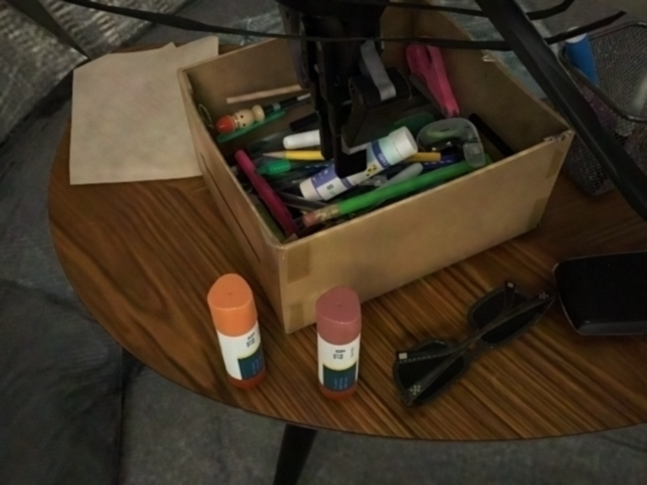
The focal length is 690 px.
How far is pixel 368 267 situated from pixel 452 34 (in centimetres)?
22.3

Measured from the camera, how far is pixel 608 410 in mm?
474

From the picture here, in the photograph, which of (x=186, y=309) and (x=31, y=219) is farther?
(x=31, y=219)

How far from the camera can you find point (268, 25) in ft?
4.562

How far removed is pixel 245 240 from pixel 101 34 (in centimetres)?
94.2

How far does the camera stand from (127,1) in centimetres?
132.4

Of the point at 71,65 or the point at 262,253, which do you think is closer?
the point at 262,253

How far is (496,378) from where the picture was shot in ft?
1.604

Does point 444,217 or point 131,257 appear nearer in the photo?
point 444,217

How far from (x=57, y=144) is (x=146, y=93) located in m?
0.651

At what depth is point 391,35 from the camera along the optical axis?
0.615 metres

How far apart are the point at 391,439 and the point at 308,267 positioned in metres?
0.131

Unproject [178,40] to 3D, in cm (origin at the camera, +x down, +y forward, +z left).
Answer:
(-41.0, 139.8, 29.5)

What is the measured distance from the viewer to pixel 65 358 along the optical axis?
95.9cm

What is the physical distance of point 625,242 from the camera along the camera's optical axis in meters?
0.562

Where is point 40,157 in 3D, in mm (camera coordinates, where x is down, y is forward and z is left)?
(-151, 1230, 505)

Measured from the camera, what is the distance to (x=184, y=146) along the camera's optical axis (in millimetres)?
630
